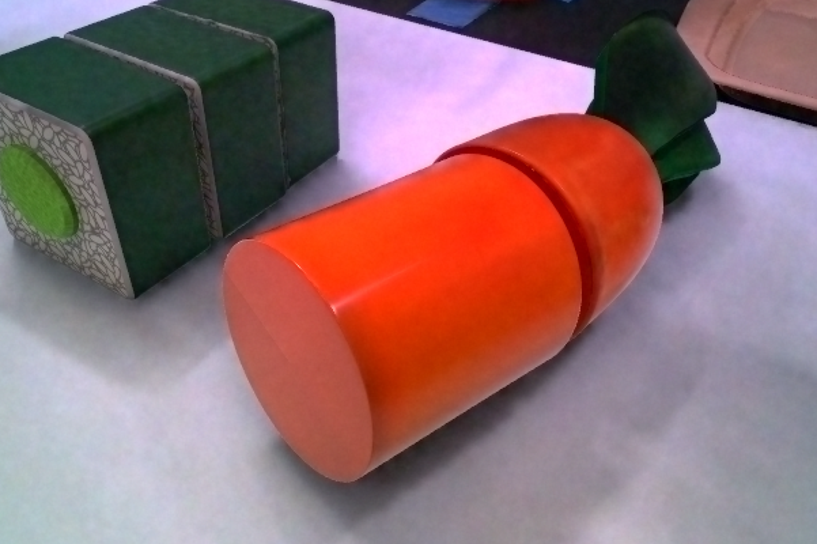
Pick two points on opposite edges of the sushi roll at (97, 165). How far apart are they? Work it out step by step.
True size: about 5.2 cm
Endpoints: (48, 38), (147, 290)
Apparent size = sqrt((147 - 48)^2 + (290 - 38)^2) = 271 px
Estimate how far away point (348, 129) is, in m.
0.199
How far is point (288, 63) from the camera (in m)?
0.156
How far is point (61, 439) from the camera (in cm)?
11.7
